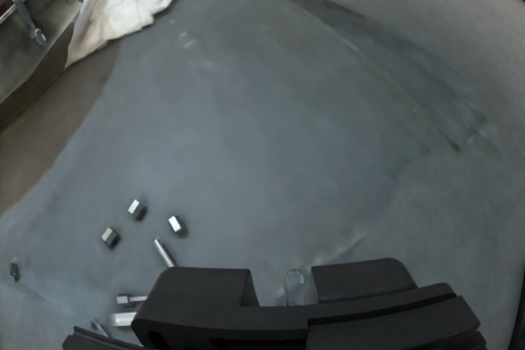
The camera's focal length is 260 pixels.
Q1. Determine, in the wrist camera frame, whether the TCP must shift up or down to point straight at the silver drum at [34, 13].
A1. up

Q2. Determine the left-right offset of the loose bolt at [126, 302] from the fingertips. Answer in centimetres. Round it.
A2. 13 left

Q3. Give the horizontal offset in the image from the fingertips to the silver drum at [34, 13]. Answer in centimetres. Round it.
A3. 32 left

Q4. vertical offset of the loose bolt at [126, 302] from the tool axis in the gripper's own frame in centimetres? Round it.
A4. 3 down

Q5. In gripper-forward terms, how far away is the silver drum at [34, 13] from the tips in centimetres? Round it.
A5. 12

